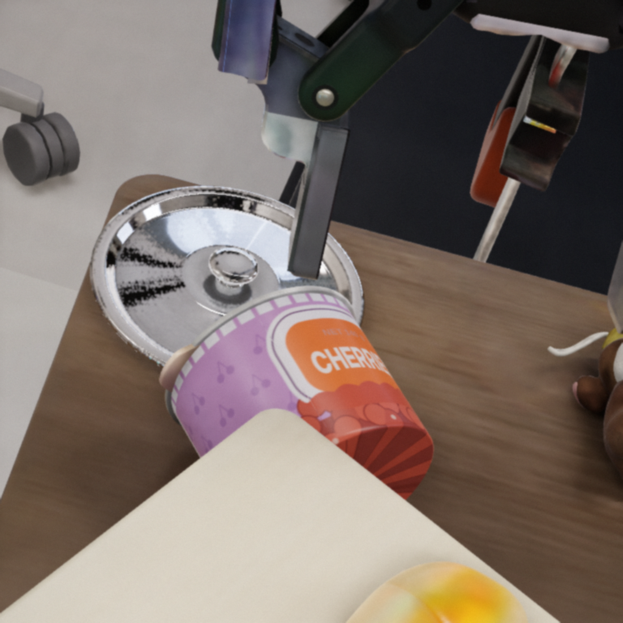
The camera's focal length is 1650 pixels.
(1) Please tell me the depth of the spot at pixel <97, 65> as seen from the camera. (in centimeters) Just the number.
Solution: 180.8
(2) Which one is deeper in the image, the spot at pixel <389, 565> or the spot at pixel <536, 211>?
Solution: spot at pixel <536, 211>
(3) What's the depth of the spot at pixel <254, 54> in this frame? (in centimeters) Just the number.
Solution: 35.3
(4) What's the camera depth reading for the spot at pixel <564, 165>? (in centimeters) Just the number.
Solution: 141.6
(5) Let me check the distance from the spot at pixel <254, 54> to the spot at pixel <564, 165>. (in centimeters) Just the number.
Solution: 108.9
